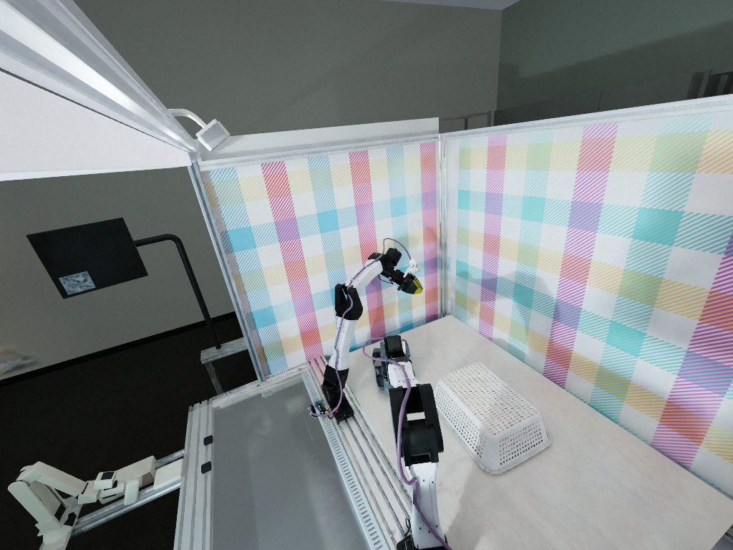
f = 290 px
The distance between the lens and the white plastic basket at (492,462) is 86.6 centimetres.
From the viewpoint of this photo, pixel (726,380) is 71.8 centimetres away.
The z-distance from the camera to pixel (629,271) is 83.9 centimetres.
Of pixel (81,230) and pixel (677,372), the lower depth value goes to pixel (677,372).
